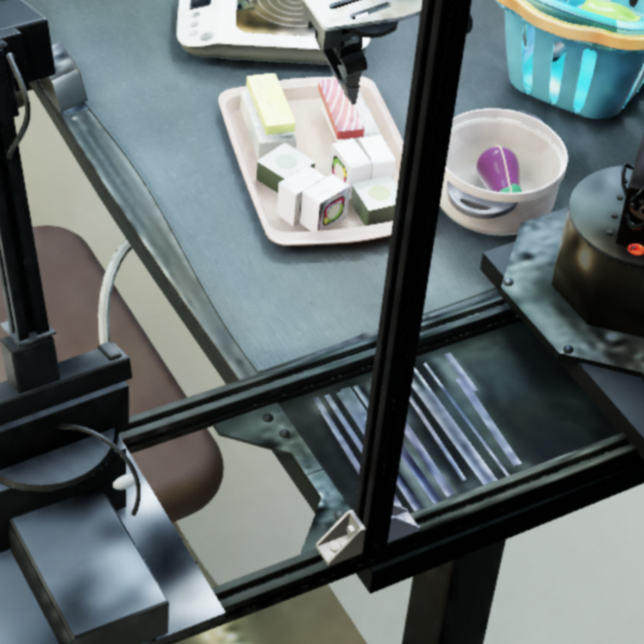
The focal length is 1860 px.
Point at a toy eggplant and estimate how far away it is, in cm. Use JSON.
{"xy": [503, 178], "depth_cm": 163.2}
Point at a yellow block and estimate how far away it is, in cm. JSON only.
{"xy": [275, 121], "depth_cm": 166.0}
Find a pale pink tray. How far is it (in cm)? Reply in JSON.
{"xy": [271, 222], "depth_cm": 161.2}
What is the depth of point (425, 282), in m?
1.166
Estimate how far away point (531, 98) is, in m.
1.776
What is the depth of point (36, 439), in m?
1.263
